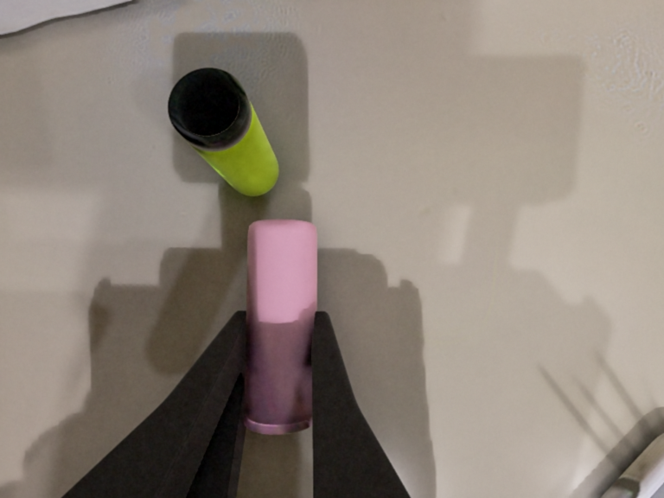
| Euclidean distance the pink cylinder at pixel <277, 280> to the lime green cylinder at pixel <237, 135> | 0.034 m. |
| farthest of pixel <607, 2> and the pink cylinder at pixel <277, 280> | Pixel <607, 2>. |
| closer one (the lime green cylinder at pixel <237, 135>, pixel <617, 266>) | The lime green cylinder at pixel <237, 135>. |
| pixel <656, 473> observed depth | 0.109 m. |
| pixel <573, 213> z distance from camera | 0.128 m. |
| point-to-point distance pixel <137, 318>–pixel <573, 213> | 0.148 m. |
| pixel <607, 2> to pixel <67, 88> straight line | 0.192 m. |
